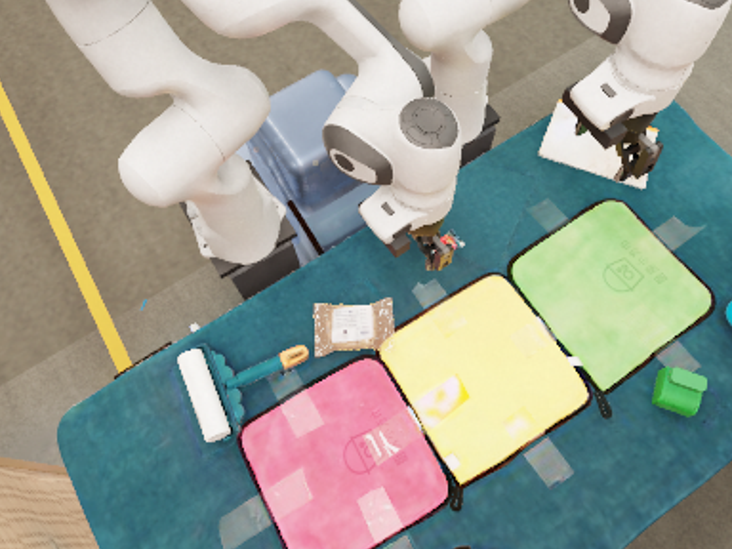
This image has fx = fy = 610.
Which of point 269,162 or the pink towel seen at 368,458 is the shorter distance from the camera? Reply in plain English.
The pink towel seen at 368,458, it seems.

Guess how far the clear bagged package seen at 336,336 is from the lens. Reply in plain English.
Depth: 1.087 metres.

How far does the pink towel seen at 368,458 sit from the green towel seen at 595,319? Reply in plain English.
0.484 metres or so.

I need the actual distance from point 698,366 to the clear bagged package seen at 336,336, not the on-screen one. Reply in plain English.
It comes to 0.646 metres.

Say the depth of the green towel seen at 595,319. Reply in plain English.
1.128 metres.

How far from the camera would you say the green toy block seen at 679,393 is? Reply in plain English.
Close to 1.041 metres.

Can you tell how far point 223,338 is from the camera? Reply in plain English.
About 1.136 metres from the camera.

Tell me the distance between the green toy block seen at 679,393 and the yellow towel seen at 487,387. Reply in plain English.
It's about 0.318 metres.

